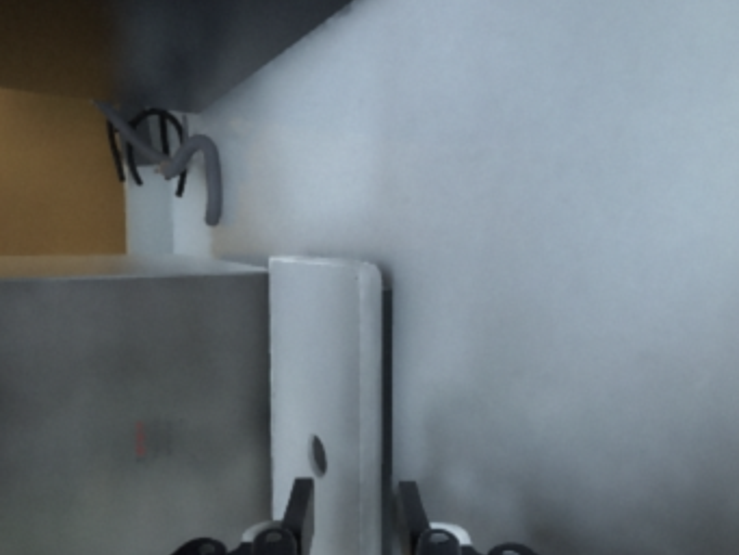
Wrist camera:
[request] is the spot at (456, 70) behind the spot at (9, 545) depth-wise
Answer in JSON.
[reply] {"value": false}
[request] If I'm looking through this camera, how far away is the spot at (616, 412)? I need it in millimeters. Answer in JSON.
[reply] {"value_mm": 136}
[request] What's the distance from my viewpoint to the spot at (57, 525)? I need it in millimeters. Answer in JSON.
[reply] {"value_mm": 229}
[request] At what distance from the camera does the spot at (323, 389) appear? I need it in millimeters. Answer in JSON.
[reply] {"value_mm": 226}
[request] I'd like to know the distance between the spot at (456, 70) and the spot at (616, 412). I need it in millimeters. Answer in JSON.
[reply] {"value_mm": 125}
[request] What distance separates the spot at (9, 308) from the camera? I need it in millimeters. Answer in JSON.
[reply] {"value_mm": 211}
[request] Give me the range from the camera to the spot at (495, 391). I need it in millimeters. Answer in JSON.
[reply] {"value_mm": 171}
